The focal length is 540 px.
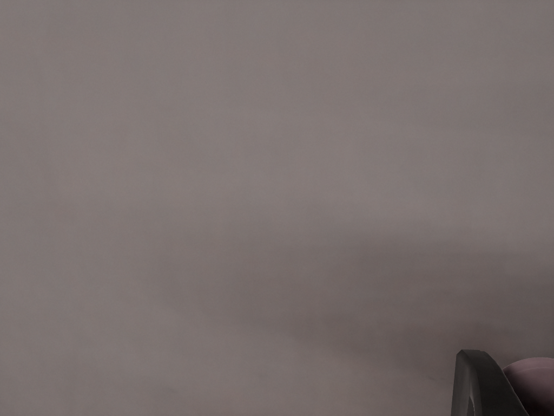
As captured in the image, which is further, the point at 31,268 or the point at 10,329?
the point at 10,329

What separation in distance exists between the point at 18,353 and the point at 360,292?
185 mm

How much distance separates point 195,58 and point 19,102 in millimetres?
74

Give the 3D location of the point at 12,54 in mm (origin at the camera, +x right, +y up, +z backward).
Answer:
(-85, 49, -173)

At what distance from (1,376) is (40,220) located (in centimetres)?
12.0

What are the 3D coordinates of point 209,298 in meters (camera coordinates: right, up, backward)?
(-0.023, -0.031, -0.188)

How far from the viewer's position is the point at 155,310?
0.203m

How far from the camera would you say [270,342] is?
186 mm

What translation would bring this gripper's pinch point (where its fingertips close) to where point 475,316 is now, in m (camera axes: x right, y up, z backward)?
(0.001, 0.007, -0.036)

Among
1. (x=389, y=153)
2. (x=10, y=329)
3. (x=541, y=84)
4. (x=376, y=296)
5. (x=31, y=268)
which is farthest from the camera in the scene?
(x=10, y=329)

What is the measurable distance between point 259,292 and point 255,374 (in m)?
0.038

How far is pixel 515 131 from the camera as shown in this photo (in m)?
0.121

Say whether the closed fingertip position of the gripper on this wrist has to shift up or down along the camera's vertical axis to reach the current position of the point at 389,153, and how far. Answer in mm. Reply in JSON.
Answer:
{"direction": "up", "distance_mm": 50}

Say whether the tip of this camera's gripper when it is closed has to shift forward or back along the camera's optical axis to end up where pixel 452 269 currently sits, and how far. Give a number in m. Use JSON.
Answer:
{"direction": "forward", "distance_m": 0.032}

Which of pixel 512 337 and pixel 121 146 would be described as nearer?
pixel 512 337

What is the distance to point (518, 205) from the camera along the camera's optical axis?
129 mm

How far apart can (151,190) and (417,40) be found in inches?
3.79

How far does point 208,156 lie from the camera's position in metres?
0.160

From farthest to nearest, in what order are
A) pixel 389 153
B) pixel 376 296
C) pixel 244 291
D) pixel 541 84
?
pixel 244 291
pixel 376 296
pixel 389 153
pixel 541 84

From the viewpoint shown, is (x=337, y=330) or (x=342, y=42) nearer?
(x=342, y=42)

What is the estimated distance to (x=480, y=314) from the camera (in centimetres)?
14.7

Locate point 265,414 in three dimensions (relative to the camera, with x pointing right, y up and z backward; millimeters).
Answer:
(-4, -78, -205)

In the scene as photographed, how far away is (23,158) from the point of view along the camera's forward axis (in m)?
0.194

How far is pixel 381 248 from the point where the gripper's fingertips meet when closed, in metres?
0.052

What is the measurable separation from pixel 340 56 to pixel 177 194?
71 millimetres

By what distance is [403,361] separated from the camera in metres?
0.165

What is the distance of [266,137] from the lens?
149 millimetres
